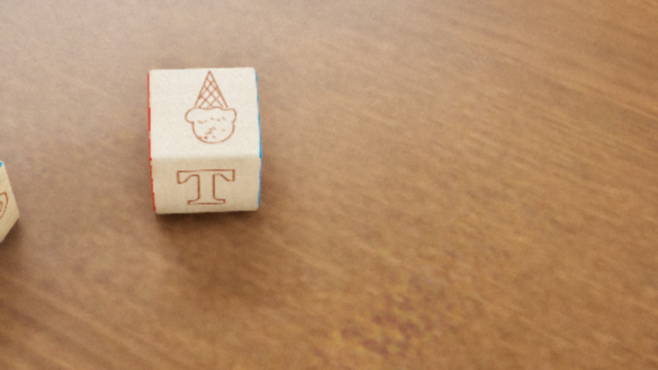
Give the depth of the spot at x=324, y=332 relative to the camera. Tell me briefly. Close to 36.0 centimeters.
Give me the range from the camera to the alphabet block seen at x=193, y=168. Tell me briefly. Estimated at 35.4 centimeters.
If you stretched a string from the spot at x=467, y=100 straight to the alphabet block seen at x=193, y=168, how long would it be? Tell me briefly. roughly 9.5 centimeters
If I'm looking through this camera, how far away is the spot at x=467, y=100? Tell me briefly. About 40.2 centimeters from the camera.
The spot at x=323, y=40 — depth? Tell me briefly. Close to 41.0 centimeters.
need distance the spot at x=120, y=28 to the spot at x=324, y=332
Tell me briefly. Approximately 11.9 centimeters.
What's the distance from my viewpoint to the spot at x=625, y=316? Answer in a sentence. The camera is 36.9 centimeters from the spot at x=625, y=316.
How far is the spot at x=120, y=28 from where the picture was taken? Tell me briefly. 40.7 centimeters or so.
